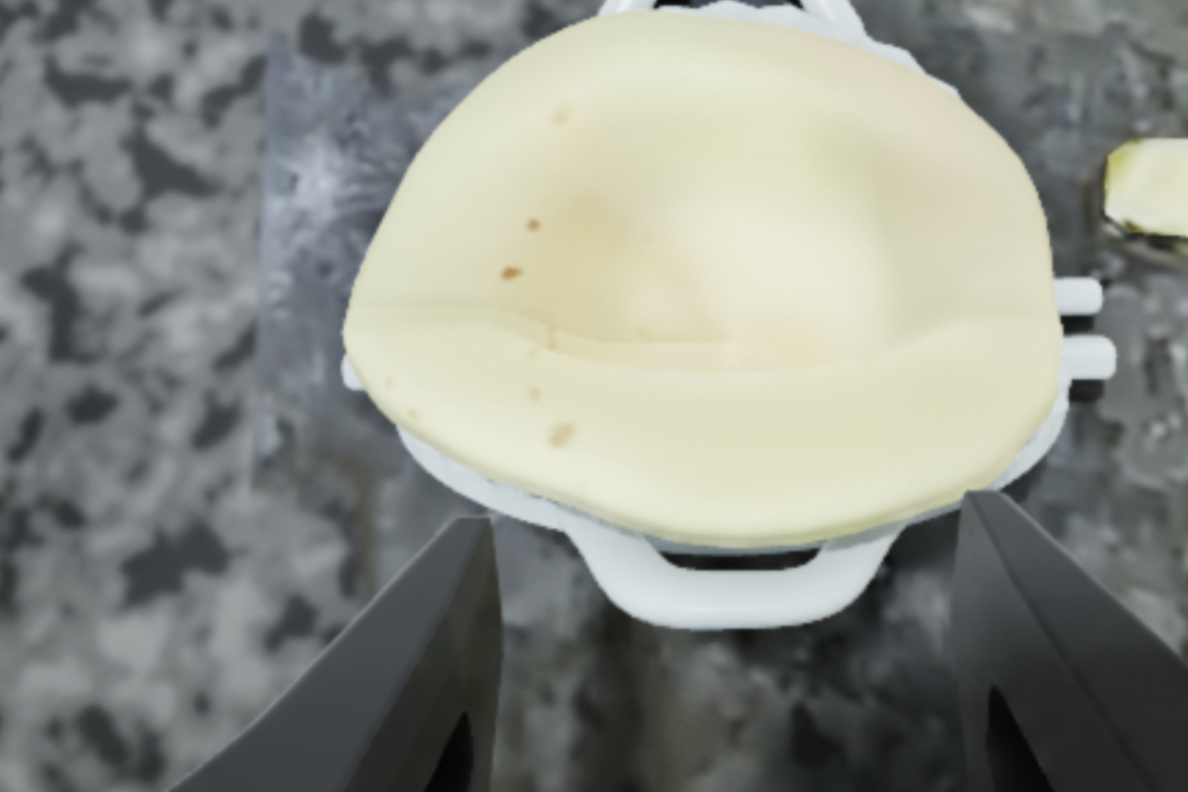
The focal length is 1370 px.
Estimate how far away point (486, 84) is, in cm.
15.7
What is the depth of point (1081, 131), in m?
0.176
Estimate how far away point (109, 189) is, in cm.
17.2
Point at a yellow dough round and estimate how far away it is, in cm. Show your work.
Position in the image: (879, 281)
Opposite edges: (410, 168), (1054, 399)
Apparent size = sqrt((1054 - 410)^2 + (399 - 168)^2) = 684 px
True size ≈ 7.6 cm
Distance from the camera = focal length * true size / apparent size = 1370 * 7.6 / 684 = 15.2 cm
